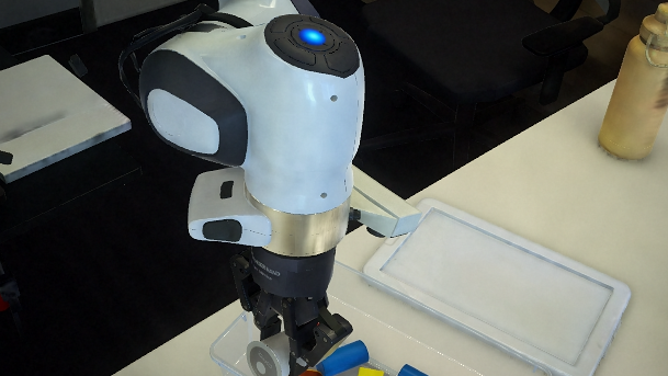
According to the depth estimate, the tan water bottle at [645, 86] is 1.28 m from the camera.
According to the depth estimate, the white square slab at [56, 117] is 1.12 m from the camera.
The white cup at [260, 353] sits 0.78 m from the camera.
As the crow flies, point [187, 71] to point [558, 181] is 0.86 m.
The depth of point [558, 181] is 1.33 m.
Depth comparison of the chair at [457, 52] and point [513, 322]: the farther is the chair at [457, 52].
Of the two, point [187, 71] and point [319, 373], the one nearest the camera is point [187, 71].
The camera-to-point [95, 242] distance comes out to 2.22 m.
